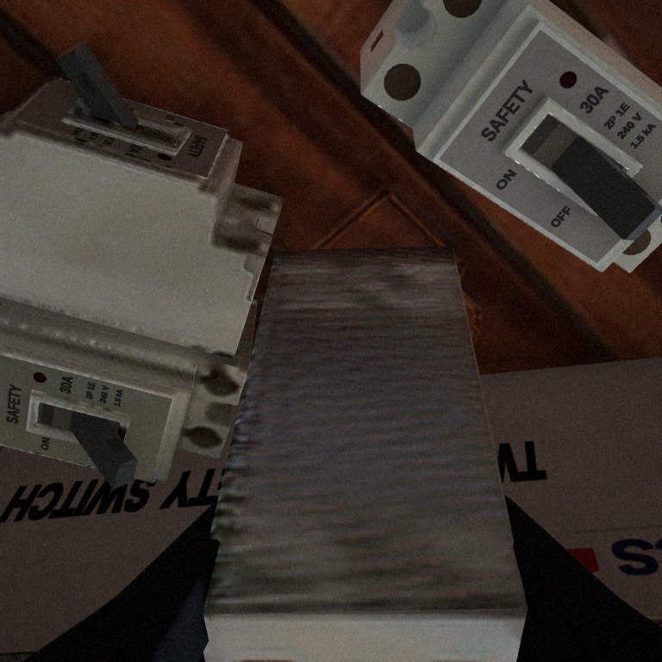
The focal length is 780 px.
The distance from the camera to the circuit breaker at pixel 384,452 is 10.3 cm.
Between the spot at 76,230 and the spot at 658,446, the one closer to the camera is the spot at 76,230.
The white breaker at pixel 165,256 has a depth from the camera of 18.7 cm.
Measured from the camera, the closer of the spot at 231,502 and the spot at 162,393 is the spot at 231,502.
The depth of the spot at 244,214 is 20.0 cm.
The camera's distance to the spot at 556,173 comes out to 15.6 cm.
Looking through the camera, the spot at 76,237 is about 18.5 cm away.
